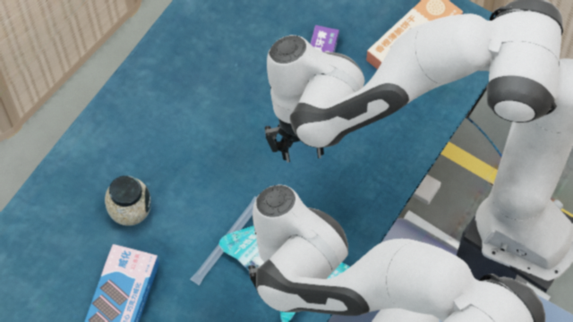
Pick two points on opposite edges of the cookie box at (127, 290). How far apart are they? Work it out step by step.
True size ≈ 10.2 cm
Edges: (99, 281), (146, 297)
Apparent size = √((146 − 99)² + (297 − 281)²) = 50 px
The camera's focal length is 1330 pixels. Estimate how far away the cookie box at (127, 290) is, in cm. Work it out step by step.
Distance = focal length × true size ÷ apparent size = 1330 × 10.2 ÷ 50 = 271.3 cm
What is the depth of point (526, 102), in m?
2.145
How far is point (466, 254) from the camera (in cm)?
288.3
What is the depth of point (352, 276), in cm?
212.4
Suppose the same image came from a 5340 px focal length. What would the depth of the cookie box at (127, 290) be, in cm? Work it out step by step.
Distance = focal length × true size ÷ apparent size = 5340 × 10.2 ÷ 50 = 1089.4 cm
